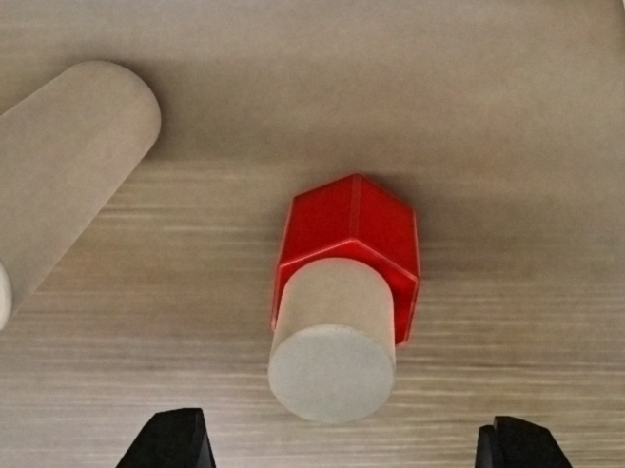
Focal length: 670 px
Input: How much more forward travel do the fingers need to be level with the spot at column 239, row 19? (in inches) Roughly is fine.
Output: 4 in
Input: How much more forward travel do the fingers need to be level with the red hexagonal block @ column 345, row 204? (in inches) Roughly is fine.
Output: 3 in
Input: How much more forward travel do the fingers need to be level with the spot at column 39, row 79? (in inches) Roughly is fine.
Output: 4 in
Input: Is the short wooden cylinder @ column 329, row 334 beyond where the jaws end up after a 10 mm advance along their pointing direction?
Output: yes
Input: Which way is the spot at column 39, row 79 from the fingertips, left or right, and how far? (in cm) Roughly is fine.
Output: 9 cm to the left
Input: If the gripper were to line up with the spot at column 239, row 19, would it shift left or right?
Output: left
